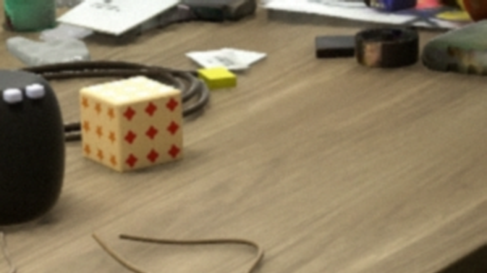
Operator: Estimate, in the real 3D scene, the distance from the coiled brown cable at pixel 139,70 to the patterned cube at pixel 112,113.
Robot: Best guess: 27 cm.
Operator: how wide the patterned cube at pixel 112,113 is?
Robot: It measures about 8 cm.
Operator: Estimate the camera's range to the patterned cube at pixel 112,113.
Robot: 245 cm from the camera.
